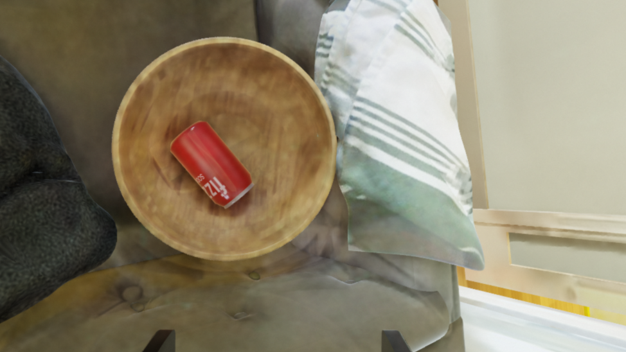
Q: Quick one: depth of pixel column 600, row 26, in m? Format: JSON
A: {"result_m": 1.250}
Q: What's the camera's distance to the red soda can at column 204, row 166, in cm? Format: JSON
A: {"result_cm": 51.5}
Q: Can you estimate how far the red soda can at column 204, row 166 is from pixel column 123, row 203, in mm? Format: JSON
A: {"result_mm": 134}
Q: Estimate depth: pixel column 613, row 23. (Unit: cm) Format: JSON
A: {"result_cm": 122.4}
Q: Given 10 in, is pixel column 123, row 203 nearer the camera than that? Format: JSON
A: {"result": false}
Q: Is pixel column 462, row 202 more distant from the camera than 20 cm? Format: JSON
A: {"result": true}
